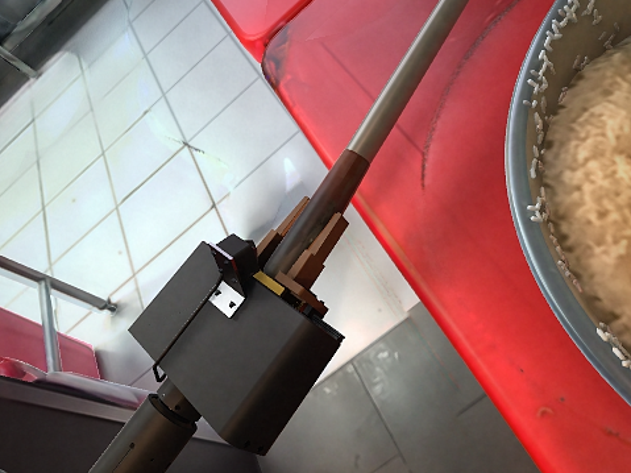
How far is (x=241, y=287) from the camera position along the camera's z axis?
0.352m

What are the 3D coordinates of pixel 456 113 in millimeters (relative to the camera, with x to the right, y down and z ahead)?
(117, -102, 444)

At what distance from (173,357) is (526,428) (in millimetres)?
231

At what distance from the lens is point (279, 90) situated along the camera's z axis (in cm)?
58.8

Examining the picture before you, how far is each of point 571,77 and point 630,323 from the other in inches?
5.67

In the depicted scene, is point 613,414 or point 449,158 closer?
point 613,414

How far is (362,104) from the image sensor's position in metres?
0.507

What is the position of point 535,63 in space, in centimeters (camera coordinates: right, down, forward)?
(11.3, -8.8, 27.3)

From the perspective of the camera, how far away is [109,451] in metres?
0.356

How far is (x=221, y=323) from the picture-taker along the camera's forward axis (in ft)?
1.181

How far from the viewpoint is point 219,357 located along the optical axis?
1.135 ft

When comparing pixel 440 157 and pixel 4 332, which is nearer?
pixel 440 157

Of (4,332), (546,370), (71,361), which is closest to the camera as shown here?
(546,370)

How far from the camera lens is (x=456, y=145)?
0.430m

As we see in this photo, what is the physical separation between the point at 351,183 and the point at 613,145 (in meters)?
0.176

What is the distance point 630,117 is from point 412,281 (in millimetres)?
187

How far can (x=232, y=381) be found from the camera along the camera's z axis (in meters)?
0.332
